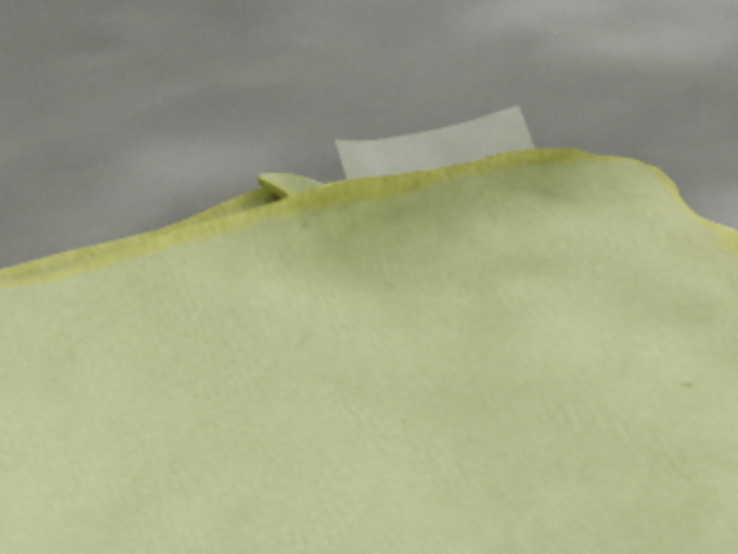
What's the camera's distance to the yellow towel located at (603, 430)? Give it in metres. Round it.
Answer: 0.36 meters.
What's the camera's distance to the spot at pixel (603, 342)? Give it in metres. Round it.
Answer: 0.39 meters.
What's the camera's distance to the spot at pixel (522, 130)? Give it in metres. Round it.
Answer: 0.44 meters.
